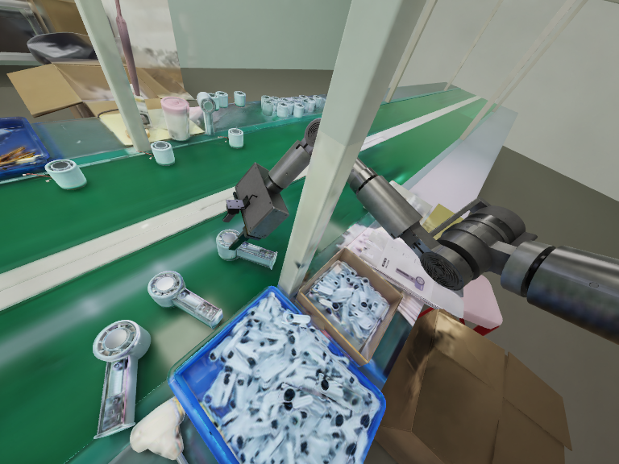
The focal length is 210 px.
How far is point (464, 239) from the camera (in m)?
0.312
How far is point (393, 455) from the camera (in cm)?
88.3
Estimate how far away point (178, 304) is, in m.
0.416
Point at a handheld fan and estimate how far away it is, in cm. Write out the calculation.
Location: (223, 250)
Edge pixels: (216, 242), (276, 254)
Apparent size = √((276 − 216)² + (254 − 242)²) = 61 px
Physical size ≈ 14.7 cm
Depth = focal length × physical size ÷ apparent size = 210 × 14.7 ÷ 61 = 50.6 cm
